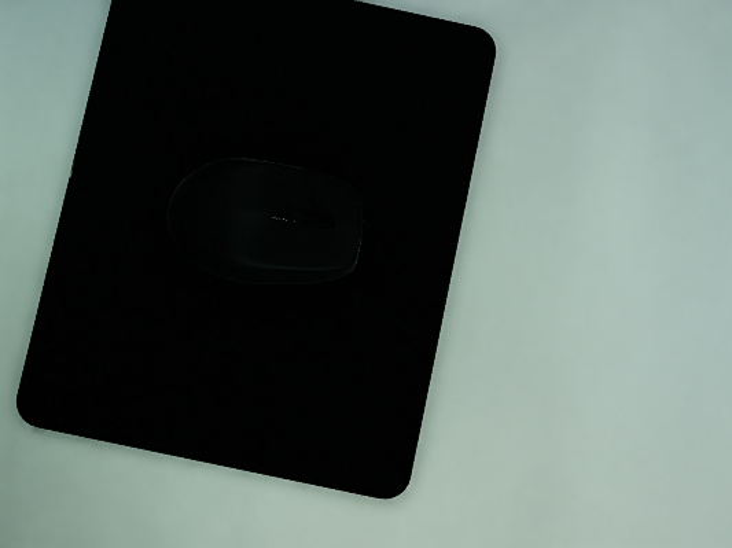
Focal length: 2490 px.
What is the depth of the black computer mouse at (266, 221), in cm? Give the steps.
True span ≈ 9.9 cm
Opposite edges: (167, 221), (362, 221)
Span in the image = 362 − 167 = 195 px
Depth = focal length × true span ÷ span in the image = 2490 × 9.9 ÷ 195 = 126.4 cm
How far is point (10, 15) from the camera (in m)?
1.309
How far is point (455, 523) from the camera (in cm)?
127.2
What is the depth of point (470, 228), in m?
1.306
